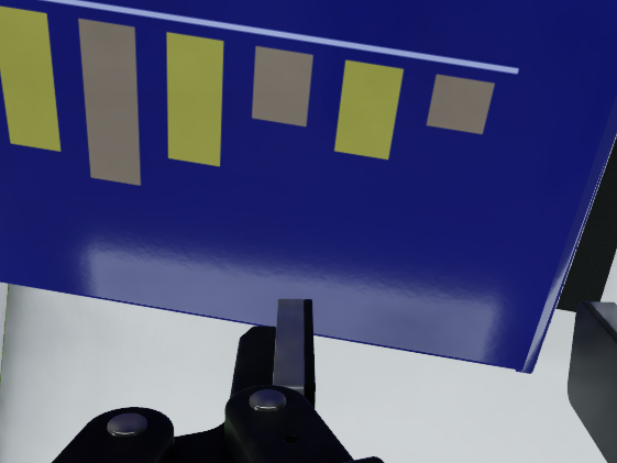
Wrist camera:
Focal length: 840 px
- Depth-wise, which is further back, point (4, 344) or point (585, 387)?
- point (4, 344)
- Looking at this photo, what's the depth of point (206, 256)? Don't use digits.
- twenty-one centimetres
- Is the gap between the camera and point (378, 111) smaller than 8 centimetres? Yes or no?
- no
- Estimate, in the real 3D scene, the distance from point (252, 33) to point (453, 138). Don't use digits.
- five centimetres
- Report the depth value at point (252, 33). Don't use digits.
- seventeen centimetres
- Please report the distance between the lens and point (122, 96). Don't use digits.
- nineteen centimetres
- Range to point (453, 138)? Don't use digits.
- eighteen centimetres
